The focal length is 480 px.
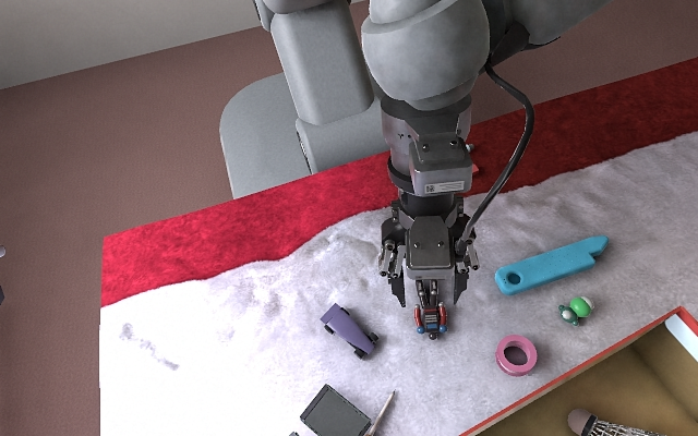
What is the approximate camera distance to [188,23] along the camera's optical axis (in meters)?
1.833

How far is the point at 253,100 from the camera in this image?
1241 millimetres

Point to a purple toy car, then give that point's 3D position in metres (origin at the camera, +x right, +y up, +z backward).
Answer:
[359, 341], at (0.012, -0.146, -0.567)

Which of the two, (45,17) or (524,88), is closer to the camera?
(524,88)

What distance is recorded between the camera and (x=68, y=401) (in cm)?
112.7

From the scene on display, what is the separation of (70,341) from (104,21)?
1184 millimetres

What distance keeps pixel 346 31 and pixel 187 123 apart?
33.47 inches

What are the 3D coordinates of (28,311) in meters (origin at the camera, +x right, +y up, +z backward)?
(-0.855, -0.249, -1.284)

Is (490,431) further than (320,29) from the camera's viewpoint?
No

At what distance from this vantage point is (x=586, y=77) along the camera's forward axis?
1.505 metres

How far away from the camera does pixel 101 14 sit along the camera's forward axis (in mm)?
1741

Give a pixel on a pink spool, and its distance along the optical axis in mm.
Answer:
[522, 368], 520 mm

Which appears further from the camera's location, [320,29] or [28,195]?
[28,195]

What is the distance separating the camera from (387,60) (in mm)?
342

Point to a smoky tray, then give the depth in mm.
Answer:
[323,416], 535 mm

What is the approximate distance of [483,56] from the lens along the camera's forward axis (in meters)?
0.349

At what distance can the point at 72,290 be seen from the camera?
1304mm

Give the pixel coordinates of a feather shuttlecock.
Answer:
[587,423]

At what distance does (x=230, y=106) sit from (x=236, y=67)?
58.6 centimetres

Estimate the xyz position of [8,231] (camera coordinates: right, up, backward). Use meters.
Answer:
(-1.032, -0.041, -1.456)

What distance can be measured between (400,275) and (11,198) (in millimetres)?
1527
